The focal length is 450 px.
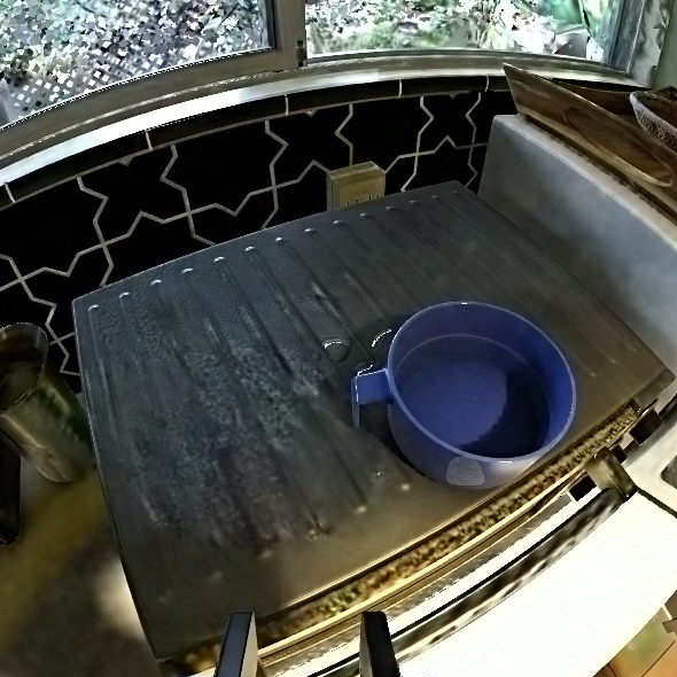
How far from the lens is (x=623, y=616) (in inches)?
14.91

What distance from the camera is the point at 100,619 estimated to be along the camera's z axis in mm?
375

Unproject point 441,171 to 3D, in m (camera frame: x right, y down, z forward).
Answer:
(0.157, -0.255, 0.641)

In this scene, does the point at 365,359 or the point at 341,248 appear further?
the point at 341,248

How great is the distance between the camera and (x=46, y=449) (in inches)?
16.77

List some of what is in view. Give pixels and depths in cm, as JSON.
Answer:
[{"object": "blue cup", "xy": [444, 394], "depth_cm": 25.2}, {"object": "metal container", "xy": [45, 417], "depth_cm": 40.7}]

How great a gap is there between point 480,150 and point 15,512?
840 millimetres

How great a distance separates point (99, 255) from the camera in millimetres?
464

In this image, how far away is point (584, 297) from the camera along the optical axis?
1.140 ft

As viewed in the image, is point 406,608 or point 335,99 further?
point 335,99

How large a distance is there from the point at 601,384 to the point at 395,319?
0.161 metres

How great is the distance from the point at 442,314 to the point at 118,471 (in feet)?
0.715

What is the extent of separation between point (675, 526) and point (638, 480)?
105 mm

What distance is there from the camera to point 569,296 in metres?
0.349

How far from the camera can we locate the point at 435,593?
1.357ft

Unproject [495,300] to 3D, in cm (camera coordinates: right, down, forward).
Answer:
(12.4, -3.2, 34.1)

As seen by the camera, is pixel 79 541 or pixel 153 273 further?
pixel 79 541

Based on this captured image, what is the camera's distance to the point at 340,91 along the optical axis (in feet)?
1.550
